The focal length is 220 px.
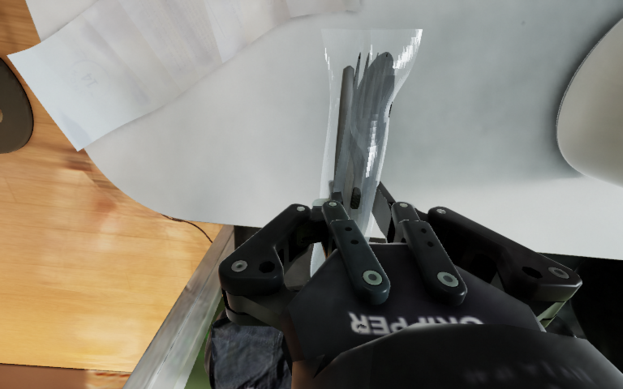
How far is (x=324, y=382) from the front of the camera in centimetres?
4.3

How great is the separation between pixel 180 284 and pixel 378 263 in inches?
59.69

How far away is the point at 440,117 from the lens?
202 mm

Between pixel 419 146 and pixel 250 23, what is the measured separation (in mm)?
181

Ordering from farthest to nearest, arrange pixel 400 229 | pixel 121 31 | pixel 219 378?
1. pixel 219 378
2. pixel 121 31
3. pixel 400 229

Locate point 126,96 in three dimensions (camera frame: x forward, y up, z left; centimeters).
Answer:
(19.3, 8.7, 16.3)

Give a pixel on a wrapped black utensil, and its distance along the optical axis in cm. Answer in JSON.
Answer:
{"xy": [380, 62], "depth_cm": 11.6}

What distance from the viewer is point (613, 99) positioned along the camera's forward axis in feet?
0.504

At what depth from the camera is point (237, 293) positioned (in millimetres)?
79

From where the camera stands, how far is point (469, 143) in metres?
0.213

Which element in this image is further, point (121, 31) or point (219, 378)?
point (219, 378)

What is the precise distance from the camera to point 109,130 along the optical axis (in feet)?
0.644

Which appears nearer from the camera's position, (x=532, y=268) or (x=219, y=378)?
(x=532, y=268)

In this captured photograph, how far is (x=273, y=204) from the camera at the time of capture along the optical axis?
24.6 cm

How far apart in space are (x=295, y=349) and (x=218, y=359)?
47.9 centimetres

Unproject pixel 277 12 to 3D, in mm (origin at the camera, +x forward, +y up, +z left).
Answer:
(167, 139, 26)

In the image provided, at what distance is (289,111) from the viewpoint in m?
0.201

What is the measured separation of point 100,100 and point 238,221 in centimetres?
16.4
